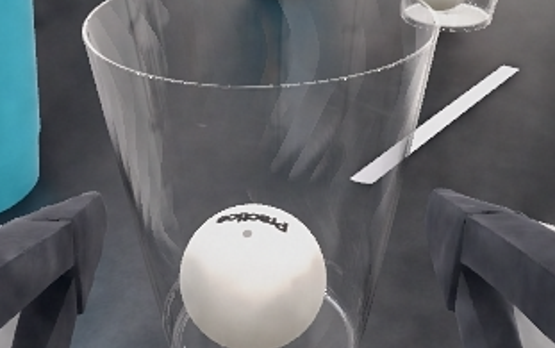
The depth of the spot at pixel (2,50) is 9 inches.
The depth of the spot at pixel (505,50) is 15 inches.
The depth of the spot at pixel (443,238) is 6 inches.
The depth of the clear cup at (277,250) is 6 inches.
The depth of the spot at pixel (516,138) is 12 inches.
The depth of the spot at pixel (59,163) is 11 inches.
